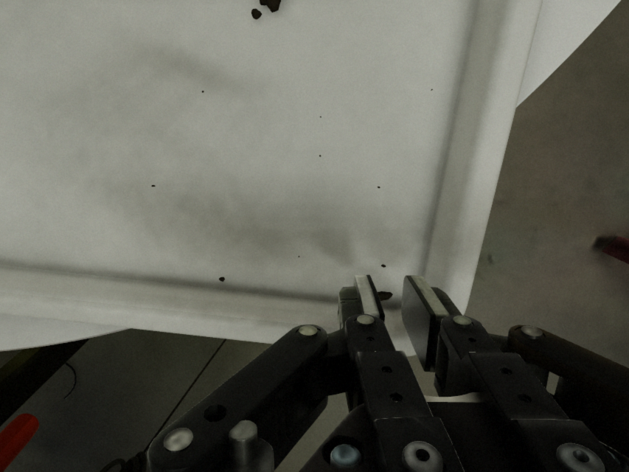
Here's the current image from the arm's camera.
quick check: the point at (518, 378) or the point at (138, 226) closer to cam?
The point at (518, 378).

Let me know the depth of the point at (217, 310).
184 mm.

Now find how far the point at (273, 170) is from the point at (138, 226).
74 mm.

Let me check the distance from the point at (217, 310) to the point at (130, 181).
75 mm.

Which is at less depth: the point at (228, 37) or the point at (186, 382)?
The point at (228, 37).

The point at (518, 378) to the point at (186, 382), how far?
1123 mm.

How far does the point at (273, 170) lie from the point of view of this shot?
185 mm.

